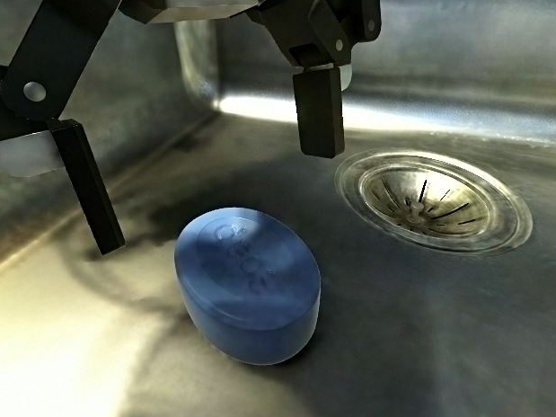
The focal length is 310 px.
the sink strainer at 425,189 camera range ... 26 cm.
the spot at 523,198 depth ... 22 cm.
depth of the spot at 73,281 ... 16 cm.
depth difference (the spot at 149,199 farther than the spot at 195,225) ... 7 cm.
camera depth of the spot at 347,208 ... 21 cm.
